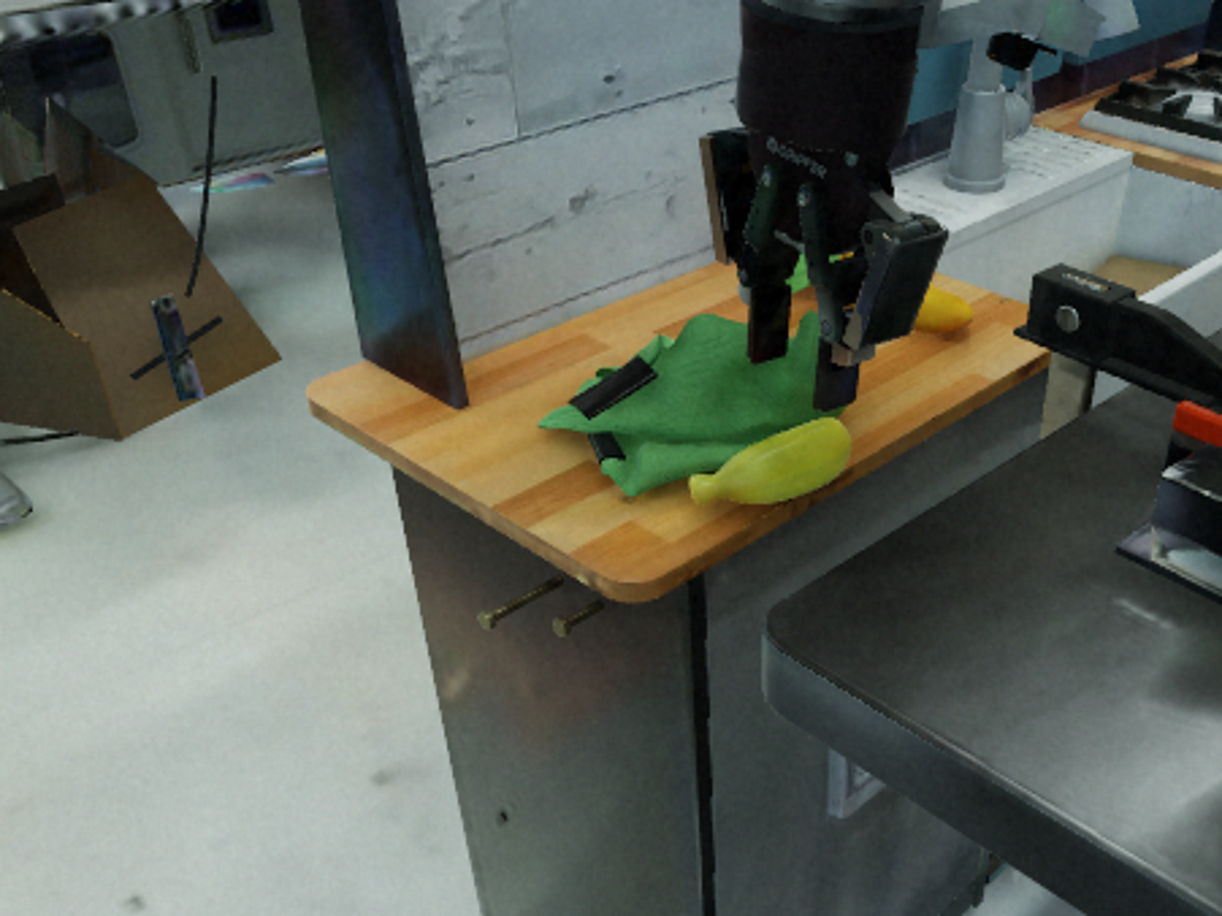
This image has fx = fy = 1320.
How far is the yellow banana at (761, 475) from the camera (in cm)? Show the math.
True size: about 8.8 cm
Opposite edges: (694, 501), (850, 441)
Size in pixels = sqrt((850 - 694)^2 + (501 - 441)^2) = 167 px
Distance = focal length * true size / size in pixels = 1320 * 8.8 / 167 = 69.6 cm
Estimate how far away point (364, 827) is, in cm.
126.1
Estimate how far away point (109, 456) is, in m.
1.801
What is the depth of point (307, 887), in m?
1.202
